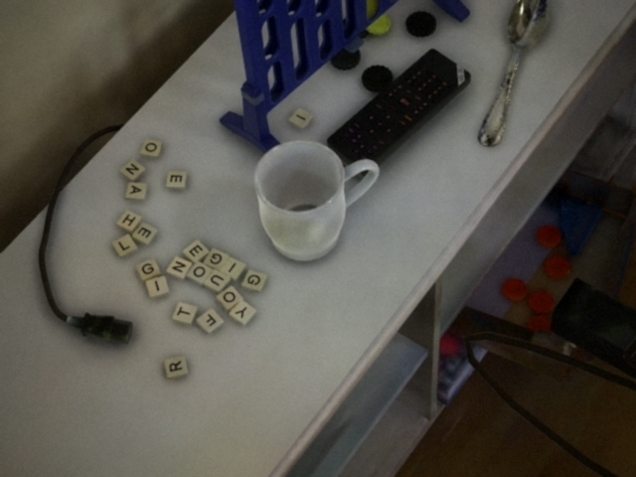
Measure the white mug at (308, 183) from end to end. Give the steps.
Actual size ≈ 10.3 cm
Edge pixels: (272, 242), (330, 149)
Apparent size = √((330 - 272)² + (242 - 149)²) = 110 px
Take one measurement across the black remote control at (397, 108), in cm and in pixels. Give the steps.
Actual size ≈ 5.6 cm
Edge pixels: (382, 91), (418, 132)
Apparent size = √((418 - 382)² + (132 - 91)²) = 55 px
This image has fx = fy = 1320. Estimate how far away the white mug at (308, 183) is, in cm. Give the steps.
Distance from the camera = focal length × actual size / apparent size = 1320 × 10.3 / 110 = 123.6 cm
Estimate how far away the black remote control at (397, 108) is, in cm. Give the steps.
Distance from the camera = focal length × actual size / apparent size = 1320 × 5.6 / 55 = 134.4 cm
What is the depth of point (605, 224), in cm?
176.9
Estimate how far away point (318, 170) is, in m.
1.24
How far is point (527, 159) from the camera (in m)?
1.32
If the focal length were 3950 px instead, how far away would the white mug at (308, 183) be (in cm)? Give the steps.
Distance from the camera = focal length × actual size / apparent size = 3950 × 10.3 / 110 = 369.9 cm
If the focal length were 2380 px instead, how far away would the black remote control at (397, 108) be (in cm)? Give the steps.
Distance from the camera = focal length × actual size / apparent size = 2380 × 5.6 / 55 = 242.3 cm
